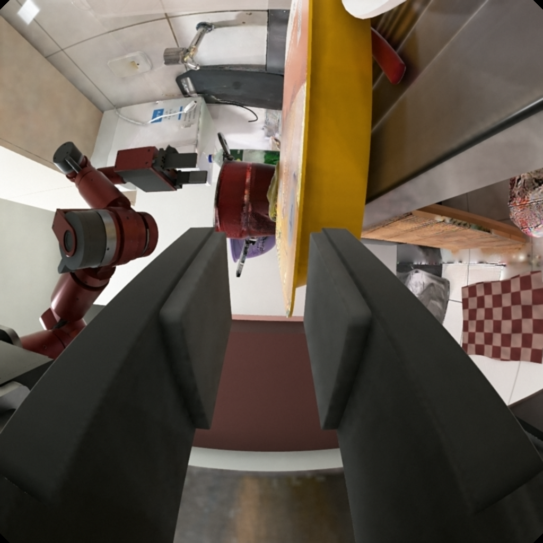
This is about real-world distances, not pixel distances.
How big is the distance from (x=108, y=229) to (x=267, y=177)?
33.5cm

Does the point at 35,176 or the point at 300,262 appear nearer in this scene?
the point at 300,262

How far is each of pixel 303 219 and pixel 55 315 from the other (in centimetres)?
54.6

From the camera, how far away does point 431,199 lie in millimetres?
104

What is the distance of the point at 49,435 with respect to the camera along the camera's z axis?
0.039 feet

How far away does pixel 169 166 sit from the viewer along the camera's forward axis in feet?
1.393

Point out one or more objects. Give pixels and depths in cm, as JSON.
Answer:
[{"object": "red pot", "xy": [231, 191], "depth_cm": 50.4}, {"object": "silver tap handle", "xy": [175, 59], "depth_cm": 38.5}, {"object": "black cutting board", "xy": [233, 90], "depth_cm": 65.4}, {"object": "red-handled spoon", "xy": [385, 52], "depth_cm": 8.2}]

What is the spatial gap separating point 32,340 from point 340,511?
48.8 cm

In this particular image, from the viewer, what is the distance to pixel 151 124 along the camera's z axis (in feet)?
2.180

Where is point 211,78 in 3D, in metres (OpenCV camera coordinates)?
(-0.172, -0.553, 0.587)

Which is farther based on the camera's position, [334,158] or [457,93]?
[334,158]

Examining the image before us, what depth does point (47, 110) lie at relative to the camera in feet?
1.404

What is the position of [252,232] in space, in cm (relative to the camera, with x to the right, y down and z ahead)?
(-4.1, -8.5, 56.4)

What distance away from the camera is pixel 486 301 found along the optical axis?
0.850 meters

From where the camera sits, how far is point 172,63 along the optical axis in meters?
0.395

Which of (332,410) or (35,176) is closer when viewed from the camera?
(332,410)

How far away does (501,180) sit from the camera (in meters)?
0.063

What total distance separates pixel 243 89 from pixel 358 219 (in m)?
0.750
